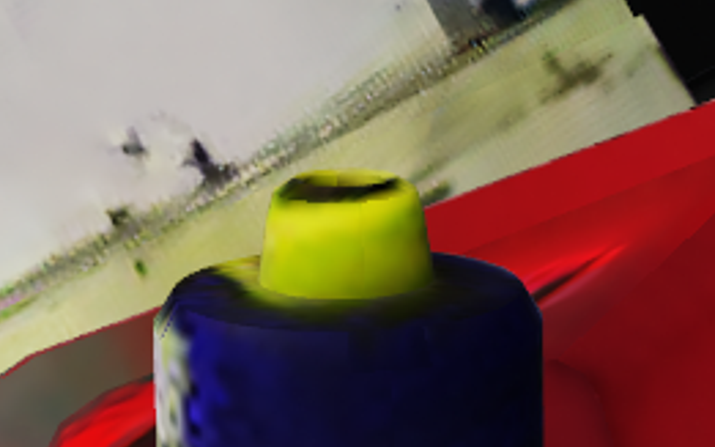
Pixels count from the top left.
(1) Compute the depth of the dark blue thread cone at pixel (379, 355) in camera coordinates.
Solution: 17.4 centimeters.
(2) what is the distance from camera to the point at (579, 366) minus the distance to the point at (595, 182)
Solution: It's 14.0 centimeters farther away.
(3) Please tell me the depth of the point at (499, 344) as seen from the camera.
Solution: The point at (499, 344) sits about 18.1 centimeters away.
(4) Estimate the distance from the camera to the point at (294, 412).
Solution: About 17.4 centimeters.
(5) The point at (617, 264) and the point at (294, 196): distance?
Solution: I'd say 23.4 centimeters.
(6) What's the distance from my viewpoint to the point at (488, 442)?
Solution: Roughly 18.1 centimeters.
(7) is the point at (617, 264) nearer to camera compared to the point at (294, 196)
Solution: No.
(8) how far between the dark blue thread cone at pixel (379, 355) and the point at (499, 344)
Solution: 1.6 centimeters or so.
